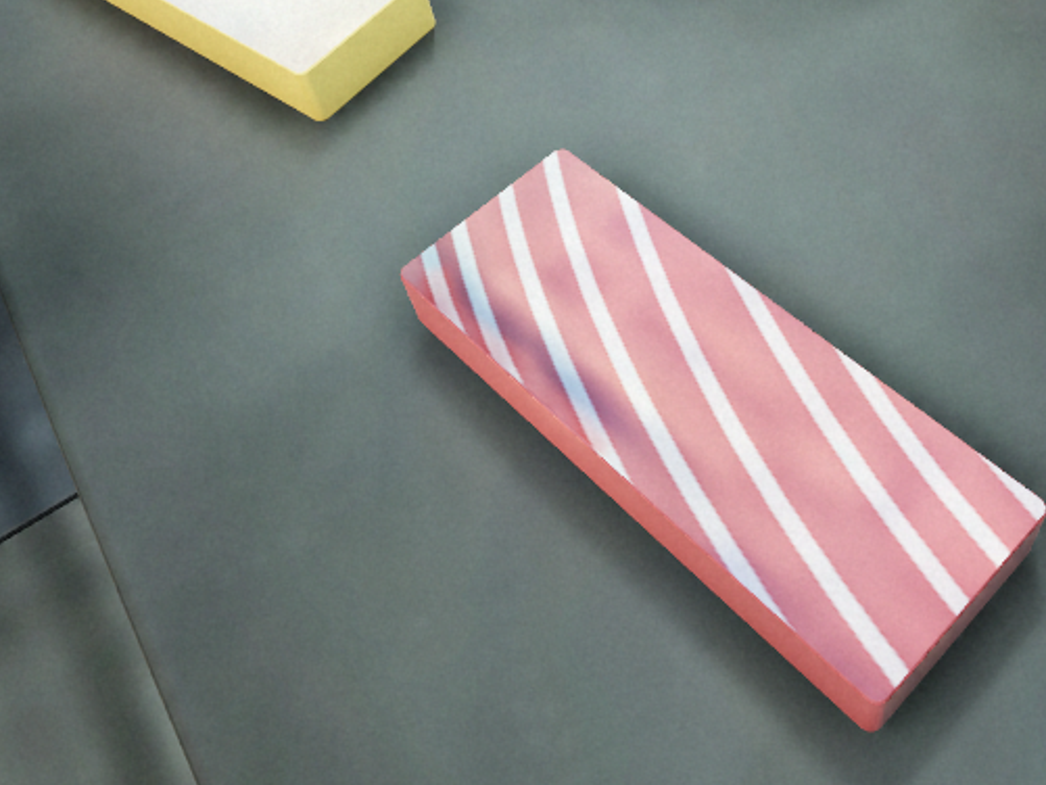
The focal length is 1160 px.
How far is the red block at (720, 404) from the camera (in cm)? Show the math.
Real size ≈ 7.6 cm
Edge pixels: (494, 198), (966, 627)
Size in pixels = √((966 - 494)² + (627 - 198)²) = 638 px
Depth = focal length × real size / size in pixels = 1160 × 7.6 / 638 = 13.8 cm
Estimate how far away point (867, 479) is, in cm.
12.2
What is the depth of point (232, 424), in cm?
14.6
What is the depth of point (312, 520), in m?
0.14
